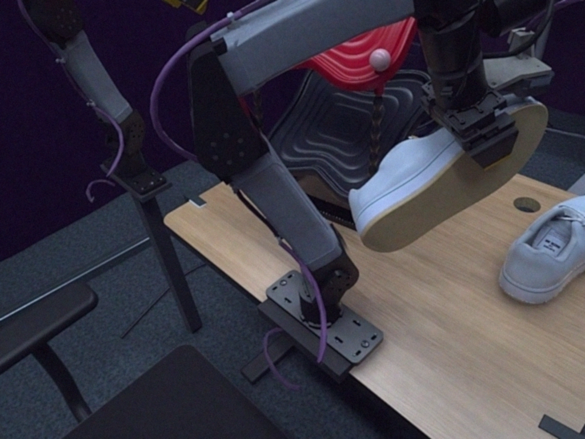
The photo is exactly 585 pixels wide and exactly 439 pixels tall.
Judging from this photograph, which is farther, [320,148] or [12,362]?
[320,148]

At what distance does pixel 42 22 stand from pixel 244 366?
3.233ft

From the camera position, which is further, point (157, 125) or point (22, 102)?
point (22, 102)

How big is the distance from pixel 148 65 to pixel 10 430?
4.516 feet

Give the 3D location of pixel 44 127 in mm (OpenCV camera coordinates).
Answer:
(-929, -345, 1692)

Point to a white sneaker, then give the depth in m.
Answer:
(540, 253), 0.651 m

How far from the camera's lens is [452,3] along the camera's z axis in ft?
1.336

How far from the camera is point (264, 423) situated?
2.522 feet

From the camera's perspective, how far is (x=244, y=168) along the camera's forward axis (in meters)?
0.460

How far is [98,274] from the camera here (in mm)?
1697

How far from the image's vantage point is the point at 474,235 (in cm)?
83.7

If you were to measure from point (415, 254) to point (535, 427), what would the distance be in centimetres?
32.7

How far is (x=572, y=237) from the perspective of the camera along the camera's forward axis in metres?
0.682

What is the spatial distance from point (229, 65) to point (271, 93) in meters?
1.958

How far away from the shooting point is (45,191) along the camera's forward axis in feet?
5.935

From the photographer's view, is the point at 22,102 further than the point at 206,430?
Yes

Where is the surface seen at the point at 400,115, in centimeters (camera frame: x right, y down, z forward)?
(20.6, -19.8, 86.0)

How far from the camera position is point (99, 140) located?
1.874m
